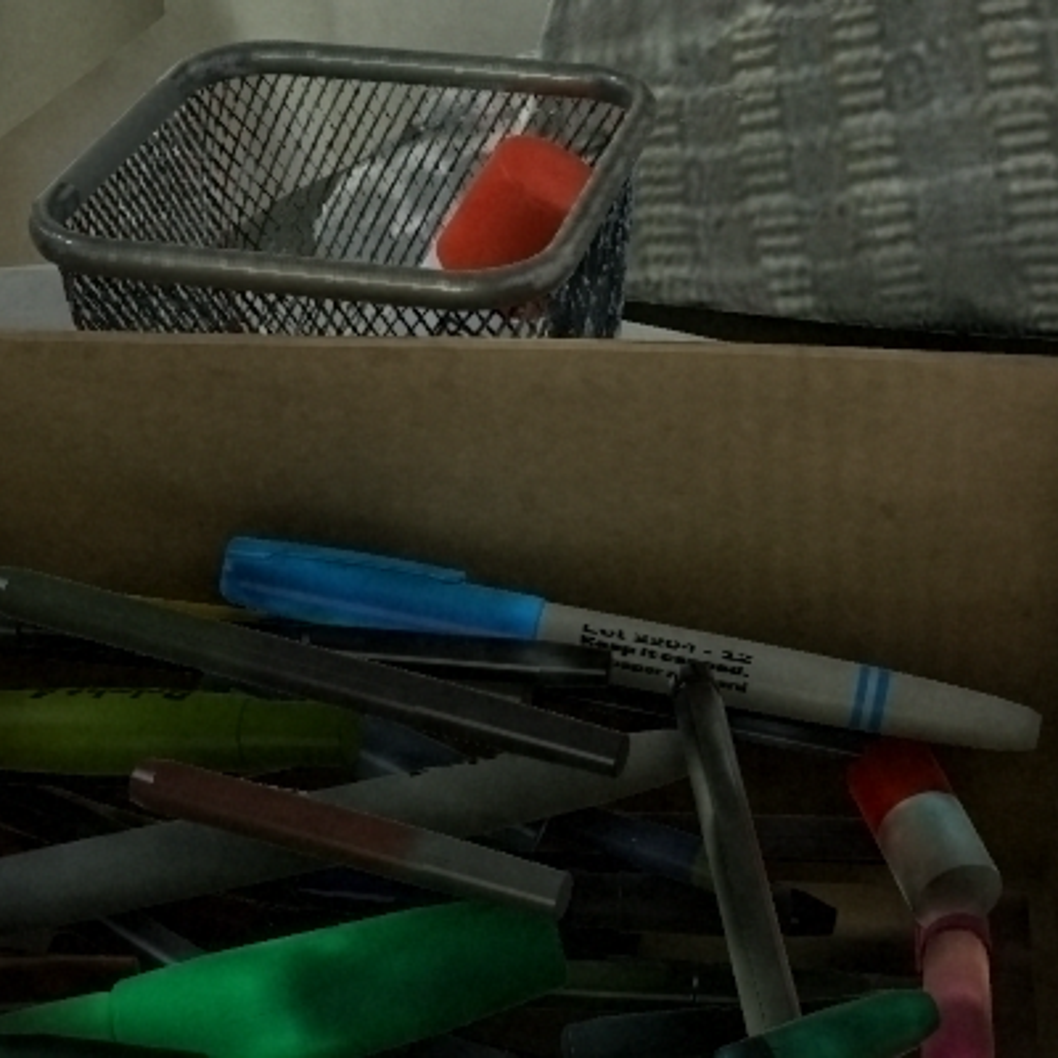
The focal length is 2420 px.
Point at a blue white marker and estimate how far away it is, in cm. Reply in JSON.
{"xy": [866, 707], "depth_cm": 39.2}
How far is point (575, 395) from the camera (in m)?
0.39
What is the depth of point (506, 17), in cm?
207.8
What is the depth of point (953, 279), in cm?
141.4
